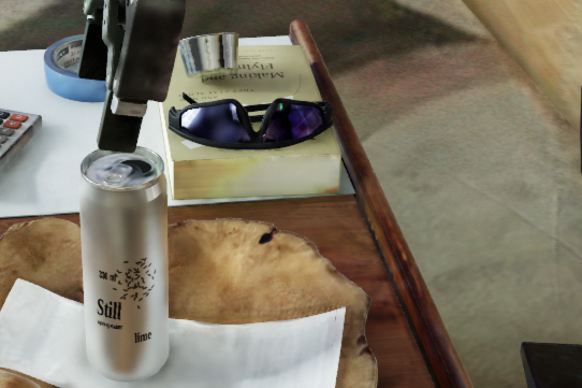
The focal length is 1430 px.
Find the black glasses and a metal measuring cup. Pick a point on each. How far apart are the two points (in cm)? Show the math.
Black glasses: at (284, 115), depth ≈ 115.6 cm
Metal measuring cup: at (194, 53), depth ≈ 122.9 cm
Difference across the image ≈ 9.0 cm
Depth difference = 122.9 − 115.6 = 7.3 cm
Straight-line distance = √(difference across the image² + depth difference²) = √(9.0² + 7.3²) = 11.6 cm
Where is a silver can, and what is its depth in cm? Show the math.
Pixel: (133, 241)
Opposite edges: (82, 265), (168, 263)
Span in pixels = √((168 − 82)² + (265 − 263)²) = 86 px
Actual span ≈ 5.5 cm
Depth = focal length × actual span / span in pixels = 1430 × 5.5 / 86 = 91.5 cm
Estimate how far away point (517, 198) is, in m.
1.890
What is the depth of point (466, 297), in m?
1.706
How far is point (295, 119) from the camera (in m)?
1.161
